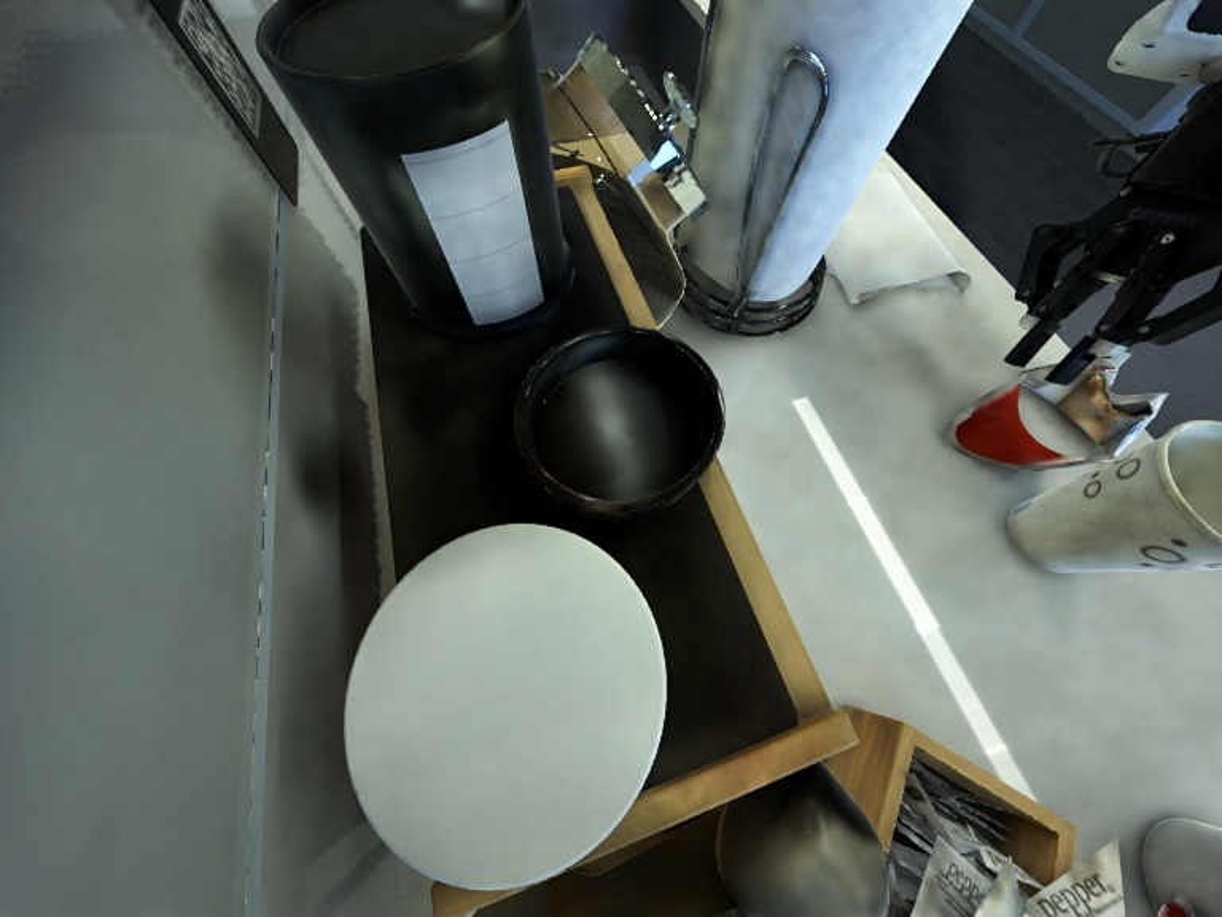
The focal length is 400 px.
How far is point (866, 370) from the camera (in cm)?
39.4
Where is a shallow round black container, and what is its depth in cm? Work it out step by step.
Location: (626, 460)
Endpoints: (549, 350), (688, 489)
Size in the image = √((688 - 549)² + (489 - 350)²) = 197 px
True size ≈ 6.6 cm
Depth = focal length × true size / size in the image = 400 × 6.6 / 197 = 13.4 cm
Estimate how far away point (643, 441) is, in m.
0.141
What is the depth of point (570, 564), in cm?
9.2
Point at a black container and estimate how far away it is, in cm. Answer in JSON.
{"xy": [435, 89], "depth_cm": 9.1}
